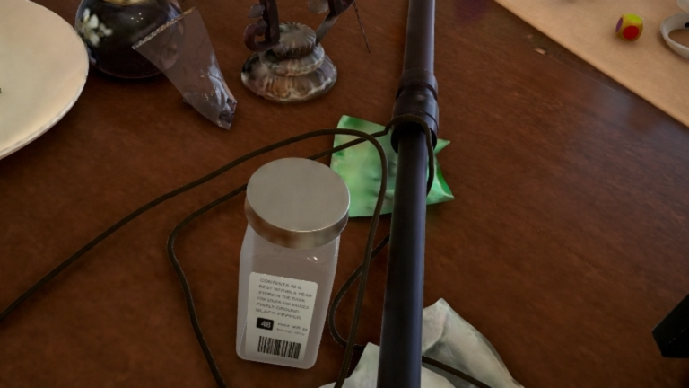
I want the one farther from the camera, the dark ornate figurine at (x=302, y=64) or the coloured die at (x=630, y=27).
coloured die
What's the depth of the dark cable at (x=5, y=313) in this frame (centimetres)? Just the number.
31.7
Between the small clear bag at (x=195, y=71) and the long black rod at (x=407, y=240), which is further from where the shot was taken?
small clear bag
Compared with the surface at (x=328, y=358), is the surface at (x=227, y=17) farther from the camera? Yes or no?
Yes
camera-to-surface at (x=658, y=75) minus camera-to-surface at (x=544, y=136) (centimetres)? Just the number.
8.4
